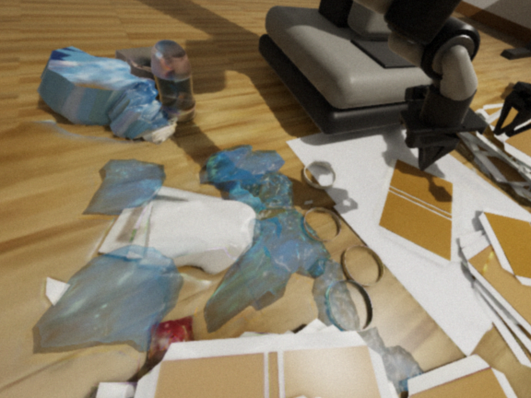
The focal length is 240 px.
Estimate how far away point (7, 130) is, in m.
0.504
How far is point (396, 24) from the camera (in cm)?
26.1
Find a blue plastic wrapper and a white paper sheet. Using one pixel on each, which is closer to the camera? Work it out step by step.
Blue plastic wrapper: at (129, 296), depth ≈ 33.2 cm
White paper sheet: at (449, 284), depth ≈ 45.7 cm
Compare the depths: 33.2 < 45.7
Answer: blue plastic wrapper
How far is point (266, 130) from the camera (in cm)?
65.4
